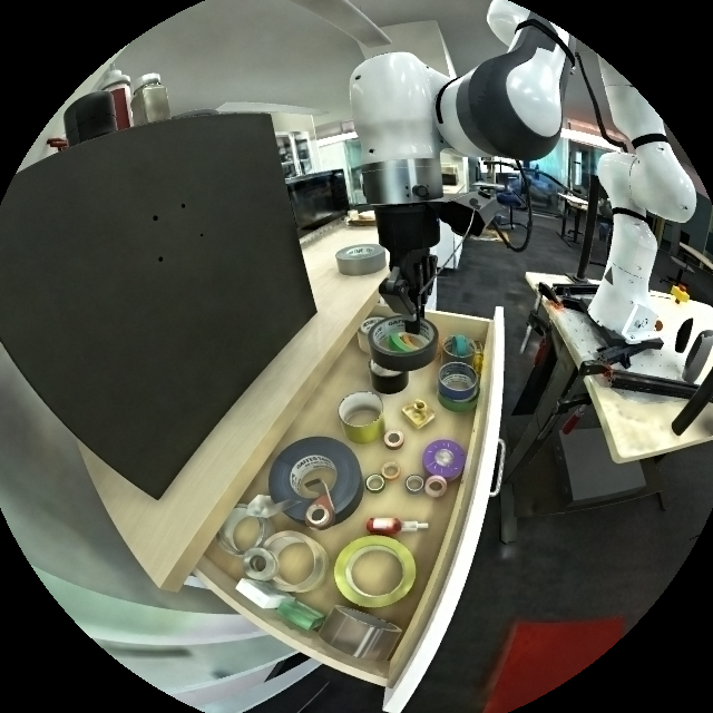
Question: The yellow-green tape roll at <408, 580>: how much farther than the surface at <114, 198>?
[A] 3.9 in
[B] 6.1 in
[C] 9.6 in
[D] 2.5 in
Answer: [A]

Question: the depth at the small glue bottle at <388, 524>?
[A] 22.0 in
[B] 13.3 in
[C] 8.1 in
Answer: [B]

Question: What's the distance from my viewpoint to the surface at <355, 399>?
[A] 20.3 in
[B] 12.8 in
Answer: [A]

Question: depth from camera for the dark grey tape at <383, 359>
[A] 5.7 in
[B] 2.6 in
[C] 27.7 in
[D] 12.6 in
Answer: [D]

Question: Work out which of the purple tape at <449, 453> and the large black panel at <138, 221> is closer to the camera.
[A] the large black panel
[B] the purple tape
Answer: [A]

